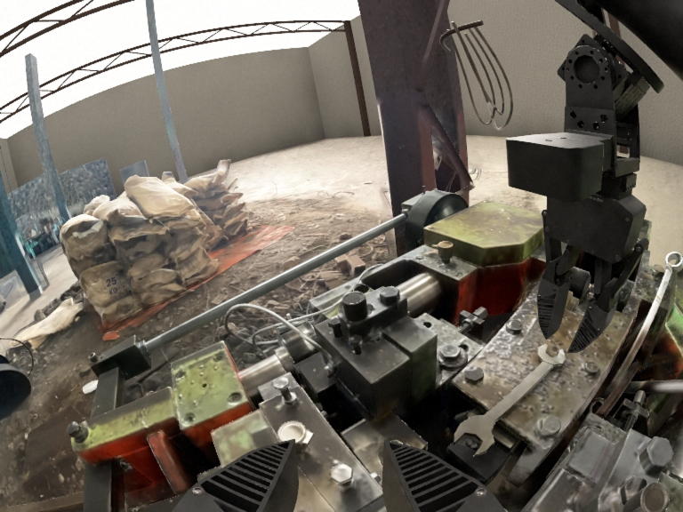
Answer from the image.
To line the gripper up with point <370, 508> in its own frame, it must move 0.083 metres down.
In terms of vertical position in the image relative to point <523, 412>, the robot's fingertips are further down.
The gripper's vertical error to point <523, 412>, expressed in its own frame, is 0.055 metres down.
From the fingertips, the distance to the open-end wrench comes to 0.191 metres.
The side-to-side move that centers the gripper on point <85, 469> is 0.342 metres left.
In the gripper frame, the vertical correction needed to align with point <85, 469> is 0.190 metres down.
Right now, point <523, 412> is 0.229 metres from the gripper tips.
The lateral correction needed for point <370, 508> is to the right.
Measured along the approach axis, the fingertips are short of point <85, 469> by 0.144 metres.
